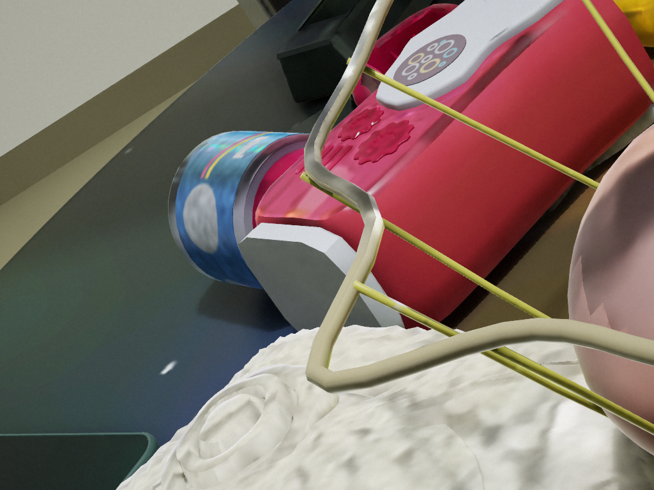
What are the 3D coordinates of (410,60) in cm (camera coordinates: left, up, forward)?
(-2.6, 5.8, 60.5)

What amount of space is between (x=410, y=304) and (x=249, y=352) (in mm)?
89

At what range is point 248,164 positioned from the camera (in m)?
0.619

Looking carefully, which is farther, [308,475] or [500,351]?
[308,475]

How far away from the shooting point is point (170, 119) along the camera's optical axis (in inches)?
34.03

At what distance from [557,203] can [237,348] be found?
0.121 meters

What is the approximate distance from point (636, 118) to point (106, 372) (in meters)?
0.213

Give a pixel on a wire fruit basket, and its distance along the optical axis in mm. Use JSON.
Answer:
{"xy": [326, 380], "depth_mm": 320}

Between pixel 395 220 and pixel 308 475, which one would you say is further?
pixel 395 220

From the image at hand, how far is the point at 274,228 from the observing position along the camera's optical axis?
1.878 ft

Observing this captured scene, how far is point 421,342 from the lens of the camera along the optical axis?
1.529ft

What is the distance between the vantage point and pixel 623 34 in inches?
23.30

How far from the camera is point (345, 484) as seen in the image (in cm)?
40.8

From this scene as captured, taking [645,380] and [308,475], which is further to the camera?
[308,475]

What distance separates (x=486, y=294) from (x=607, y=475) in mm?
204

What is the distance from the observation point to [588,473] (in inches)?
14.97

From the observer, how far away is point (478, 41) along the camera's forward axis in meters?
0.589

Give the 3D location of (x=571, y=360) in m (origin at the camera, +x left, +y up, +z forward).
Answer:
(-0.053, -0.025, 0.416)
